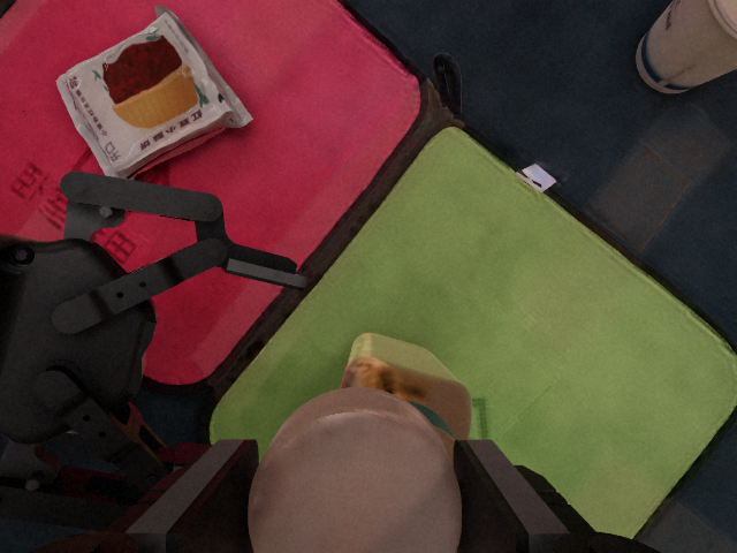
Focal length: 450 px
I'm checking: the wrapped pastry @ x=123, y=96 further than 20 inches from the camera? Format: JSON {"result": false}
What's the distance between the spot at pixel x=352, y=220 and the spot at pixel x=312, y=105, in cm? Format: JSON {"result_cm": 8.7}
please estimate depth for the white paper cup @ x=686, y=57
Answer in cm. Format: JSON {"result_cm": 28.3}
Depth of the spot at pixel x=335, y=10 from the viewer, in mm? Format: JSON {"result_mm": 326}
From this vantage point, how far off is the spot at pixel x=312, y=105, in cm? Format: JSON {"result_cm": 32.3}
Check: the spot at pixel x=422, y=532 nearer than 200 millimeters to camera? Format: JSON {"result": true}
